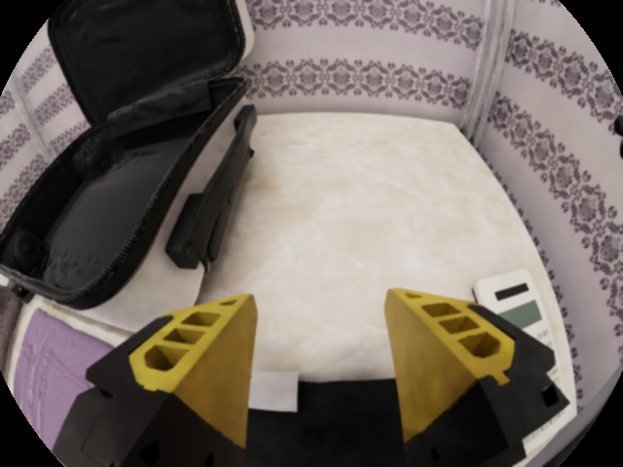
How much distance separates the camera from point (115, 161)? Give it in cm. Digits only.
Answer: 33.0
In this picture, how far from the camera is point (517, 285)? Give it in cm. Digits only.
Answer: 15.9
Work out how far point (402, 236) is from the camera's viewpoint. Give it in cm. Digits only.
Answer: 21.6
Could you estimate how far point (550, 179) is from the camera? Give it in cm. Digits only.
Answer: 20.5
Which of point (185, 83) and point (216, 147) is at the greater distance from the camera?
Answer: point (185, 83)
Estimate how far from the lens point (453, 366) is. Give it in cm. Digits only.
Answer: 4.1
